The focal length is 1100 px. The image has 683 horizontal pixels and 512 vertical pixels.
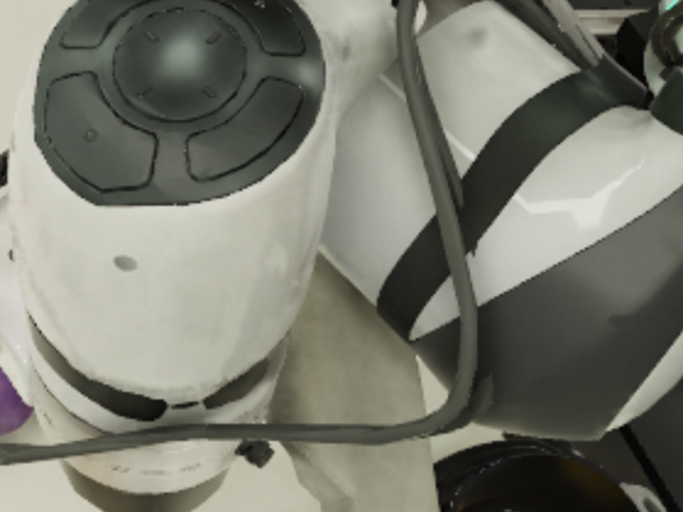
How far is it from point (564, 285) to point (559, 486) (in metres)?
0.399

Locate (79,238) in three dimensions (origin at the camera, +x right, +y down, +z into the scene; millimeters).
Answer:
(-61, -4, 256)

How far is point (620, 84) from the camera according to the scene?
0.329m

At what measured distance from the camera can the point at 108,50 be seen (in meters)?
0.255

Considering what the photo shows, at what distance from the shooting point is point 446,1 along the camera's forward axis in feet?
1.062

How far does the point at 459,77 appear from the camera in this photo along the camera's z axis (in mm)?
309

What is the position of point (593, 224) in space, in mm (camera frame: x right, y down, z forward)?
(66, -8, 292)

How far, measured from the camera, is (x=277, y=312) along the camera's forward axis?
11.71 inches

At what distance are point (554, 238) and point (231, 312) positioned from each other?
8.7 cm

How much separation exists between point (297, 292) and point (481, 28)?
0.307ft

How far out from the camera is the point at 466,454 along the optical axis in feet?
2.257

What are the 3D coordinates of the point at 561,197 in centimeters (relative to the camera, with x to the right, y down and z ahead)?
(5.8, -1.6, 29.5)

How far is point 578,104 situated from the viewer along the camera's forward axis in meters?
0.307

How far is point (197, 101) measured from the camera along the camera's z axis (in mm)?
250

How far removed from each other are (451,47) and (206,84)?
0.089m

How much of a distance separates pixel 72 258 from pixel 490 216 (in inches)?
4.36

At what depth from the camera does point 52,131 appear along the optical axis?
0.251m
